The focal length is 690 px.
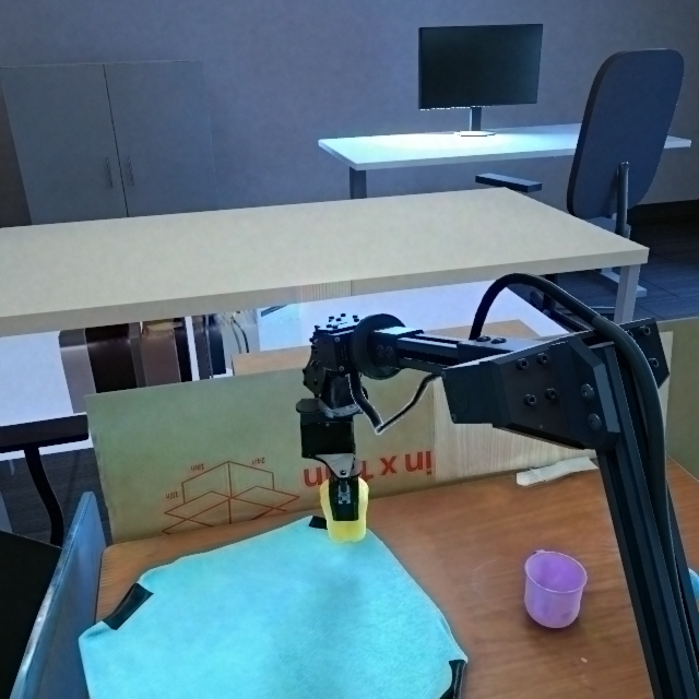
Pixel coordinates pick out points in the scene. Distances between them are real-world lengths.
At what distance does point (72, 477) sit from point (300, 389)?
1577mm

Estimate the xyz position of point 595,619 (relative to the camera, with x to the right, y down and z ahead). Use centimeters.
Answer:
(22.0, 24.1, 61.4)

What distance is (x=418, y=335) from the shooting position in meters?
0.475

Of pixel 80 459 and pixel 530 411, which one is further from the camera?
pixel 80 459

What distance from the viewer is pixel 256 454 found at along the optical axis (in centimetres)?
74.0

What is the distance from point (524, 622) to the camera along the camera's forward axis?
2.016ft

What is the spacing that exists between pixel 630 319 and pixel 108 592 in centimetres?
129.8

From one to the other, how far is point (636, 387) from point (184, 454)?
20.49 inches

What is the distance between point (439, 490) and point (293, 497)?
169mm

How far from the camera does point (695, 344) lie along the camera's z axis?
83.4 centimetres

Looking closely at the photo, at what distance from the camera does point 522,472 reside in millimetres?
818

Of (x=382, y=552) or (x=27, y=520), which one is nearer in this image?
(x=382, y=552)

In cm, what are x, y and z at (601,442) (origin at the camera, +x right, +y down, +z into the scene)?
(11.3, 4.2, 31.0)

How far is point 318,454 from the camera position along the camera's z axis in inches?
24.15

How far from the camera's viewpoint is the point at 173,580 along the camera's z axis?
0.671 metres

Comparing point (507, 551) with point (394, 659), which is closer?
point (394, 659)

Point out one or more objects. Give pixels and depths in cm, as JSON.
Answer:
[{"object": "purple cup", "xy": [565, 589], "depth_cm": 63.1}]

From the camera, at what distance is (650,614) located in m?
0.316
